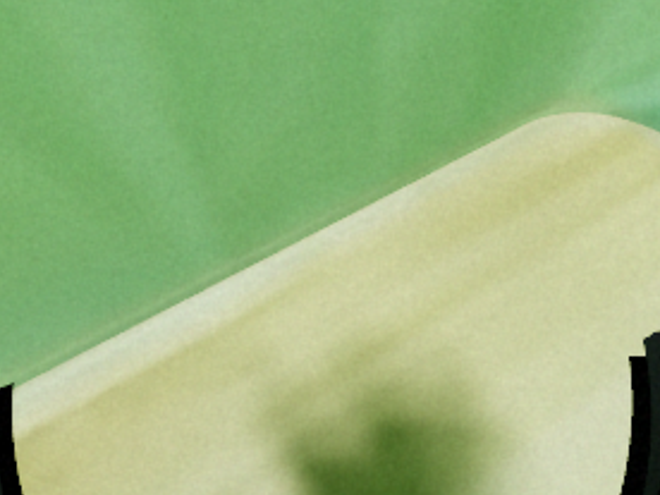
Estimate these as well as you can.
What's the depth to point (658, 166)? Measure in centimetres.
16.9 cm
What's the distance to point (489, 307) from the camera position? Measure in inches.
5.4 in
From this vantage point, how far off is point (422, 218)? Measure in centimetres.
15.6 cm
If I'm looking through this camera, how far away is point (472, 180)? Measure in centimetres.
16.5 cm
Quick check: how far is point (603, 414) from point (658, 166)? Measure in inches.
4.3 in
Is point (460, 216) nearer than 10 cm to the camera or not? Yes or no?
no
